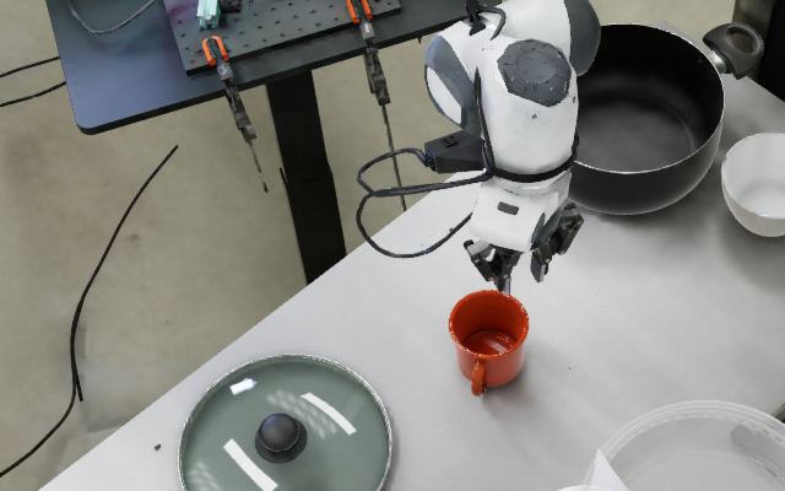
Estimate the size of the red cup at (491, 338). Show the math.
Physical span ≈ 11.2 cm
Edge pixels: (469, 293), (512, 379)
Span in pixels = √((512 - 469)² + (379 - 293)²) = 96 px
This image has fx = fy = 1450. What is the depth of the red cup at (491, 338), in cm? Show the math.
Depth = focal length × physical span / span in pixels = 1450 × 11.2 / 96 = 169.2 cm
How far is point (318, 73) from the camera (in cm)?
321.7
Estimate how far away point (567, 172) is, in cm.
143.5
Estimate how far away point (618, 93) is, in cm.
192.5
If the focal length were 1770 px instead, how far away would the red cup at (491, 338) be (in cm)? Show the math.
Depth = focal length × physical span / span in pixels = 1770 × 11.2 / 96 = 206.5 cm
